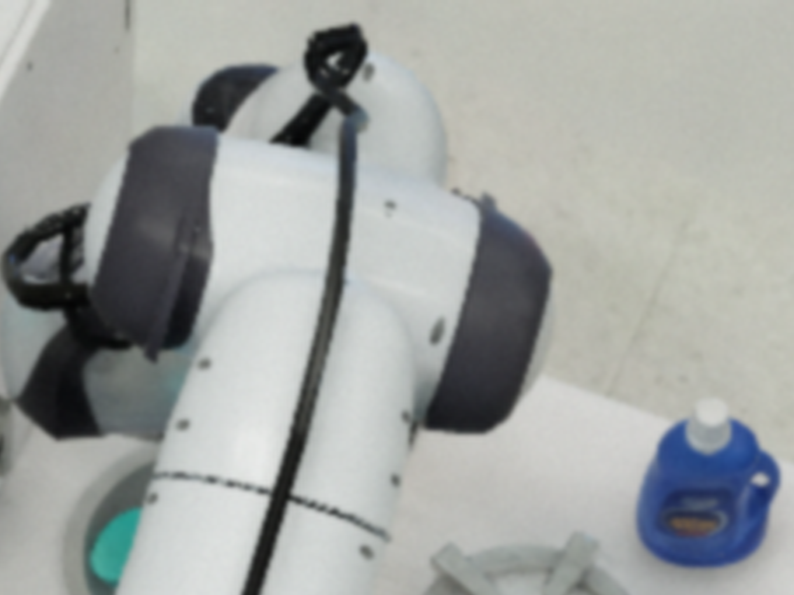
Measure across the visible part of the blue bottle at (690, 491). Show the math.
True span ≈ 7.7 cm
Edge pixels: (640, 491), (776, 491)
Apparent span = 776 − 640 = 136 px
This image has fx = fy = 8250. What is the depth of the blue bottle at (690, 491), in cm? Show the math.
Depth = focal length × true span ÷ apparent span = 8250 × 7.7 ÷ 136 = 467.1 cm
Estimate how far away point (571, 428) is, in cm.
465.9
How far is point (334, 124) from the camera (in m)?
3.826
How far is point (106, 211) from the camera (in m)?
3.753
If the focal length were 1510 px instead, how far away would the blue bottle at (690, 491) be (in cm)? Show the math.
Depth = focal length × true span ÷ apparent span = 1510 × 7.7 ÷ 136 = 85.5 cm
